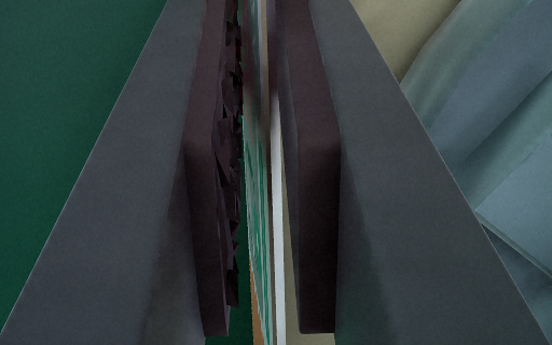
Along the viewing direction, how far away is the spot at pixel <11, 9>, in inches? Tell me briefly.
The distance between the lens and the spot at pixel <11, 9> is 4.8 in.
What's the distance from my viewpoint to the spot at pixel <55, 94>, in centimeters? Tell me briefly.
From the viewpoint of this photo, the spot at pixel <55, 94> is 12.8 cm away.
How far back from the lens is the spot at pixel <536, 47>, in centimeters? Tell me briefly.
The distance between the lens and the spot at pixel <536, 47> is 9.1 cm.
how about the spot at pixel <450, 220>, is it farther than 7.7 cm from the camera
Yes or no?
No
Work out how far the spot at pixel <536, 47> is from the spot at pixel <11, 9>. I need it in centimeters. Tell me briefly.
The distance from the spot at pixel <536, 47> to the spot at pixel <11, 9> is 9.2 cm.
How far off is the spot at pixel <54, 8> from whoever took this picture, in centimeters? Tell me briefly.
The spot at pixel <54, 8> lies at roughly 12.2 cm from the camera.
